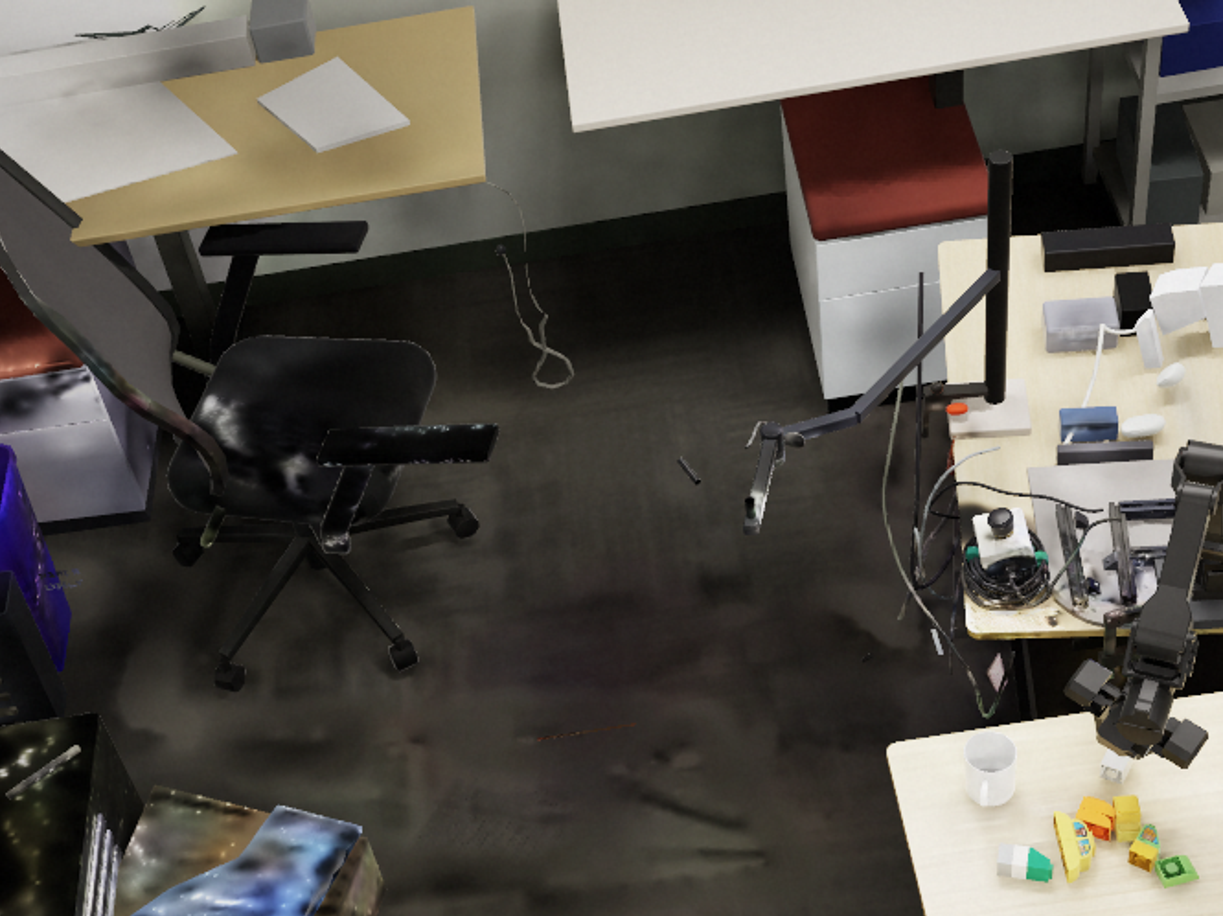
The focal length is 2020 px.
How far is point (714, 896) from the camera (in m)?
3.76
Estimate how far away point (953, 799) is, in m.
2.82
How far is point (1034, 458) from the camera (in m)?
3.24
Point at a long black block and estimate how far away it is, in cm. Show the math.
Position in the image: (1080, 254)
Edge pixels: (1040, 252), (1174, 242)
Size in the image = √((1174 − 1040)² + (252 − 242)²) = 134 px
True size ≈ 22.4 cm
Depth = focal length × true size ÷ size in the image = 2020 × 22.4 ÷ 134 = 337.7 cm
